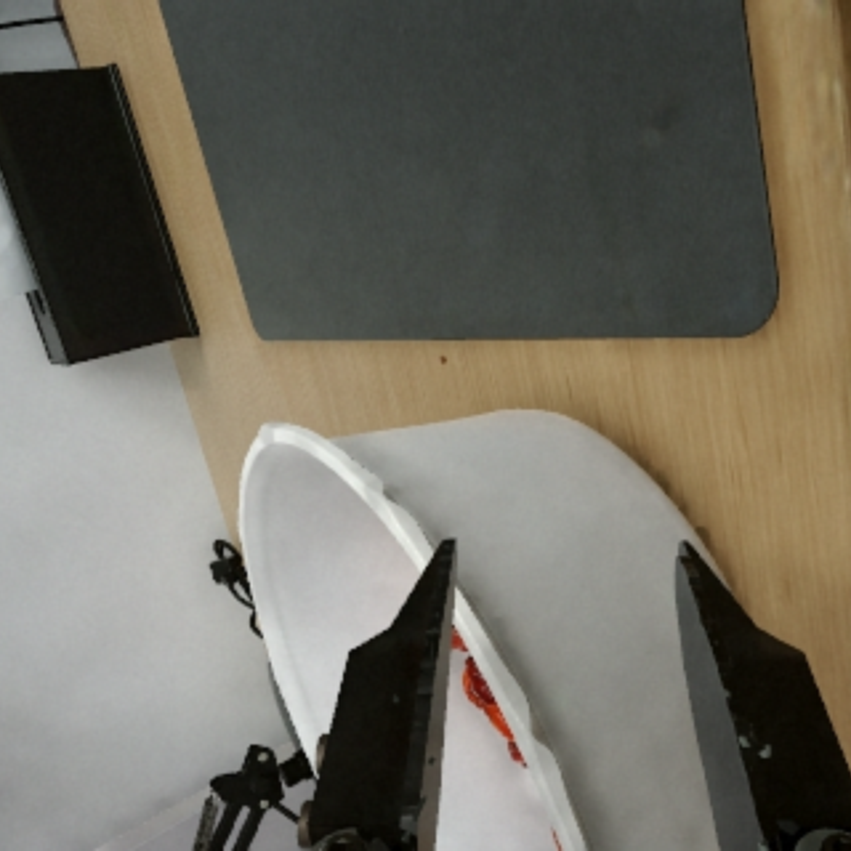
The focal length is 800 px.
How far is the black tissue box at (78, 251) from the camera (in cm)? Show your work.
Real size ≈ 19.8 cm
Opposite edges: (37, 72), (102, 355)
Size in the image = √((102 − 37)² + (355 − 72)²) = 290 px
Distance from the camera = focal length × real size / size in the image = 800 × 19.8 / 290 = 54.6 cm
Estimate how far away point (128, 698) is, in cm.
74.6
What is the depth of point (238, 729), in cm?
81.1
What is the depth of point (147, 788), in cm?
76.4
